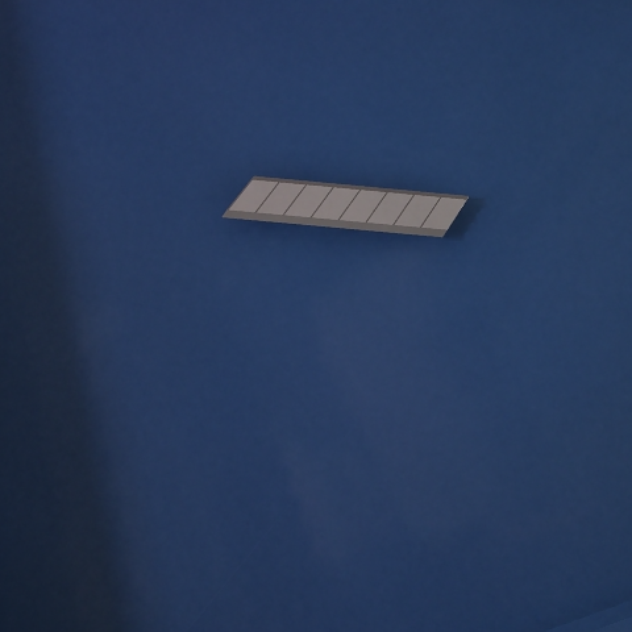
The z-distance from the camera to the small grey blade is 15.4 centimeters.
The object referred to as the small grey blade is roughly 4.0 centimeters long.
